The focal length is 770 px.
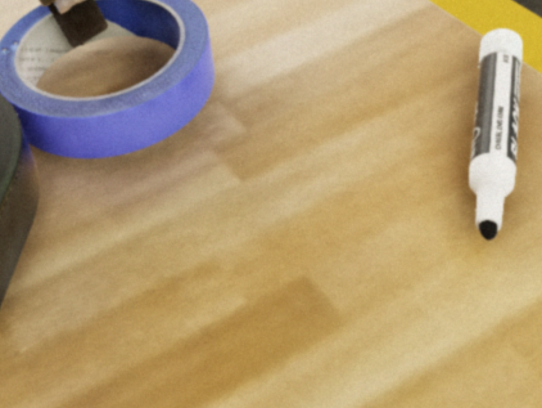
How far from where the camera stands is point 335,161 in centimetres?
33.3

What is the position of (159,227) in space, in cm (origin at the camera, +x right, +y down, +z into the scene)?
(-4.6, 0.9, 31.4)

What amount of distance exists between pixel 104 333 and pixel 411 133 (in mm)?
157

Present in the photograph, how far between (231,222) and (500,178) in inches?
4.10

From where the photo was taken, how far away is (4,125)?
1.032 feet

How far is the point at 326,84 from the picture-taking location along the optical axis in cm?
36.8

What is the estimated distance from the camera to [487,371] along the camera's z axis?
26.5 cm

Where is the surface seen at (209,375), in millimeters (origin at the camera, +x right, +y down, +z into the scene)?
(-21, 58, 268)

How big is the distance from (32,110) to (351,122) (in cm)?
14.1

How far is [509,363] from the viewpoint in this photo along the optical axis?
0.266 m

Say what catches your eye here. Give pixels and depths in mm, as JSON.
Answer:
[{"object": "blue tape roll", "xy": [86, 120], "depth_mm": 318}, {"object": "white marker", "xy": [500, 131], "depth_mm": 314}]

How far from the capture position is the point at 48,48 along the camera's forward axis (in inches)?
14.83

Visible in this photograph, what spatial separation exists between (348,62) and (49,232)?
0.165 m

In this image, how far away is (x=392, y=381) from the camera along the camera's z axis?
264mm

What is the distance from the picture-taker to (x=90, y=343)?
27.9 cm
